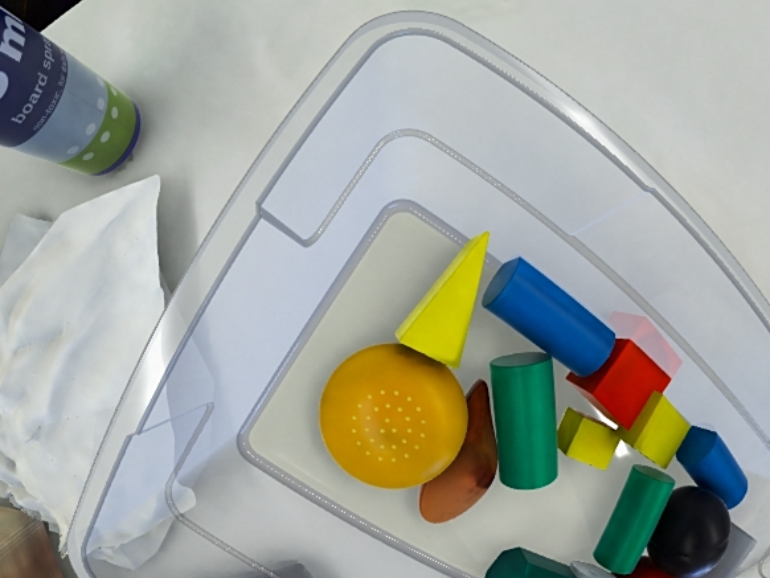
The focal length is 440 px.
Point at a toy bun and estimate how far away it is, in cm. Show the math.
Position in the image: (404, 392)
Endpoints: (325, 384), (458, 450)
Apparent size = √((458 − 325)² + (450 − 384)²) = 148 px
Actual size ≈ 6.9 cm
Distance from the camera = focal length × actual size / apparent size = 440 × 6.9 / 148 = 20.5 cm
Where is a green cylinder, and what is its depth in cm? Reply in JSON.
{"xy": [642, 509], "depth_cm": 19.2}
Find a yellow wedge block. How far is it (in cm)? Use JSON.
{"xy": [454, 300], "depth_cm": 17.7}
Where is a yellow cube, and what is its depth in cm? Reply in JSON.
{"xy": [589, 441], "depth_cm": 19.3}
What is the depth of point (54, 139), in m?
0.142
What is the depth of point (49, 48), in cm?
11.2
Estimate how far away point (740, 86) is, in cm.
18.1
